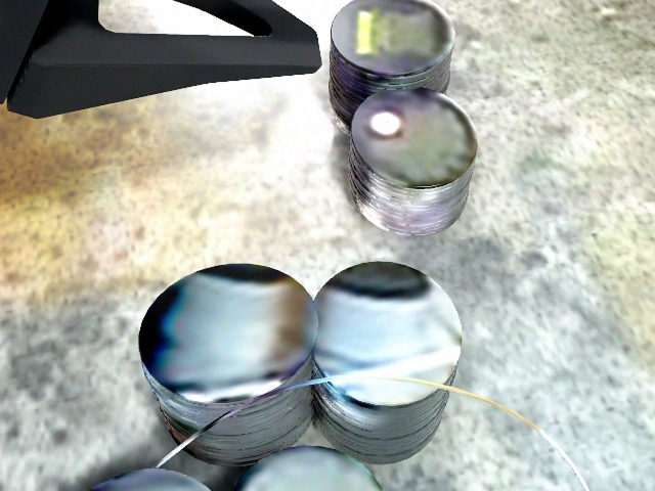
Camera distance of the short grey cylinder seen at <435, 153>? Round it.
Around 10 in.
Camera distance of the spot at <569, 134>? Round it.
Around 11 in.
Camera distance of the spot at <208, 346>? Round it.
Around 8 in.
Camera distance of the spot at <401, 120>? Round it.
Around 10 in.
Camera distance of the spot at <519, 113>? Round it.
Around 12 in.
